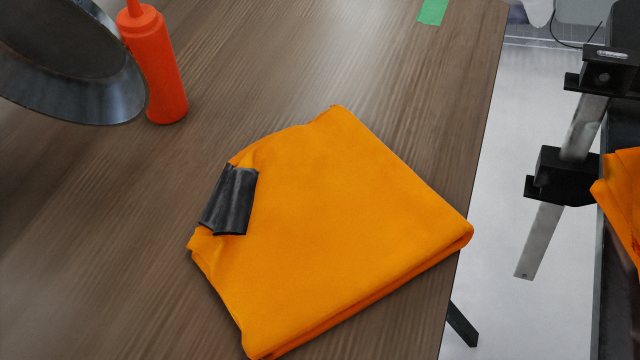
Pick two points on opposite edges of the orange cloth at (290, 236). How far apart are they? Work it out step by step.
Physical size ≈ 14.7 cm
Edges: (211, 284), (407, 166)
Size in pixels = √((407 − 211)² + (284 − 166)²) = 229 px
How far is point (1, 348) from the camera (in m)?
0.324
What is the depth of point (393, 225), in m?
0.343
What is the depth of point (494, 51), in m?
0.489
